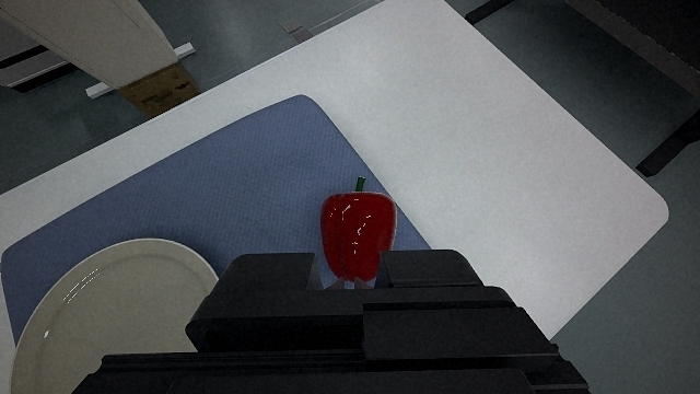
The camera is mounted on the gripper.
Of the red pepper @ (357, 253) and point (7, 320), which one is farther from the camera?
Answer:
Point (7, 320)
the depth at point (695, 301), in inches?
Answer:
37.3 in
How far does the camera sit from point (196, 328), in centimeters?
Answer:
3.7 cm
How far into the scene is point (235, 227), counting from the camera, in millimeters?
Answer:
249 mm
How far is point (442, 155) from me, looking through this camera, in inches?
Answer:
12.9 in
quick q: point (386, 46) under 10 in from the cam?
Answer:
No
